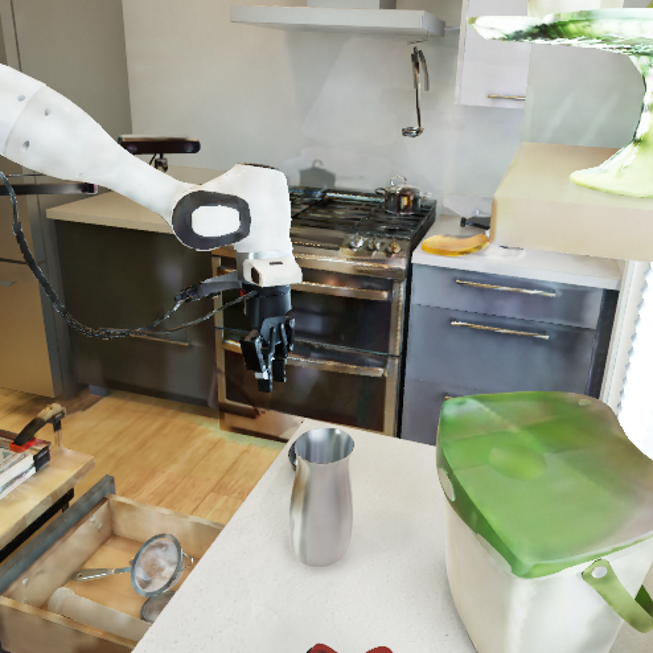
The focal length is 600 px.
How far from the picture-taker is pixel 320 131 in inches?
104.23

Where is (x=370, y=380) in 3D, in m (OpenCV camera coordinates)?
(0.169, 0.193, 2.254)

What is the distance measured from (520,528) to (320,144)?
7.723ft

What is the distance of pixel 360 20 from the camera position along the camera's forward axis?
6.370ft

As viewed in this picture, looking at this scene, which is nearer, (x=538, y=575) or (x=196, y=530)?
(x=538, y=575)

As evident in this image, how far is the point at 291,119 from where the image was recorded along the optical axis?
2670mm

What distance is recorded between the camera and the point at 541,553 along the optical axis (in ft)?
1.755

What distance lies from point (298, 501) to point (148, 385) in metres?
2.064

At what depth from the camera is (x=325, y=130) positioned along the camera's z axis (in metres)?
2.637

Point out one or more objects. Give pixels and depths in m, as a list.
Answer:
- steel tumbler (323, 452): 0.816 m
- drawer (501, 361): 2.125 m
- green glass cake stand (614, 29): 0.321 m
- white bin (562, 484): 0.600 m

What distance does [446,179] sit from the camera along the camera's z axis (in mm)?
2547

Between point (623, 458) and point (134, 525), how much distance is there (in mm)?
976

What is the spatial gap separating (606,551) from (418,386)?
5.748ft

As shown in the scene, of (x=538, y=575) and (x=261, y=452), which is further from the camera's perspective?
(x=261, y=452)

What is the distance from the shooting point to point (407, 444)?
104.2 centimetres

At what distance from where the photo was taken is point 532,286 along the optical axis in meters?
1.980

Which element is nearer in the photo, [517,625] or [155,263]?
[517,625]

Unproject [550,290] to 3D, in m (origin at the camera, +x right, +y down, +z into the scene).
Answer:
(0.761, -0.125, 1.965)
